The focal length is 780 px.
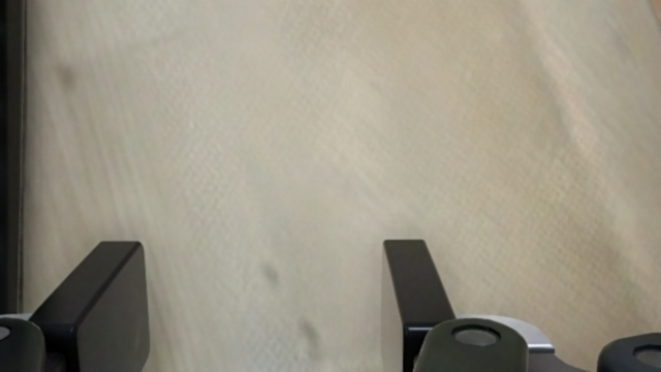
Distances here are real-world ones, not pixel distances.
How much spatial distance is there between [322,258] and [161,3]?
0.217 feet

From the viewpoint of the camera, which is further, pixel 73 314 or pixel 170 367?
pixel 170 367

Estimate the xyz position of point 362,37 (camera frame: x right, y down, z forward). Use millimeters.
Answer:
(7, -32, 170)

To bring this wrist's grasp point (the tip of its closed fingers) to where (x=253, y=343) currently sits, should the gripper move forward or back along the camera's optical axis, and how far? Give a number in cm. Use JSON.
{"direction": "forward", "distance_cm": 2.6}

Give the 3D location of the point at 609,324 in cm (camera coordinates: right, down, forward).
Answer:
(5.8, 2.9, 16.2)

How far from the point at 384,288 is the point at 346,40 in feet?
0.213

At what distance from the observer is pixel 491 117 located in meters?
0.168

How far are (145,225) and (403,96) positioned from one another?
0.062m

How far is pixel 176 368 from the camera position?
0.162 metres

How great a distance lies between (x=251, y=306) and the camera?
0.163 metres

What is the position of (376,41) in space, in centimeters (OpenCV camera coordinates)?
(1.0, -3.1, 17.0)

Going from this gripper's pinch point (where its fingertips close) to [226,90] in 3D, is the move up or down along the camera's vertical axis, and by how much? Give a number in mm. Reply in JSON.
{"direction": "up", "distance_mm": 40}

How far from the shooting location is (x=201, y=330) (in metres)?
0.163

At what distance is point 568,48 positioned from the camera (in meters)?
0.169

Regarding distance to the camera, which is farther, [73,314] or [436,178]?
[436,178]

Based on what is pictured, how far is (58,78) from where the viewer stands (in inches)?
6.68

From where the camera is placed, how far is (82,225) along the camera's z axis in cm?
16.6

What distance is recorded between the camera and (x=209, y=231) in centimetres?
16.5

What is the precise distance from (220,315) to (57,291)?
58mm

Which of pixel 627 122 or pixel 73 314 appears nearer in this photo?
pixel 73 314

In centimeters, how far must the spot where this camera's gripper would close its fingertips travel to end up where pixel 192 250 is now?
3.4

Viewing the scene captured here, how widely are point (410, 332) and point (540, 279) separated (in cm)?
7.4

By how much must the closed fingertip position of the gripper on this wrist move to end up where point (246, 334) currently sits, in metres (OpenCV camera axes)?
(-0.006, 0.012, 0.026)

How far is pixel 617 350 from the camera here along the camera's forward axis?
0.276 ft

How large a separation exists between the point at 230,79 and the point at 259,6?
0.68 inches
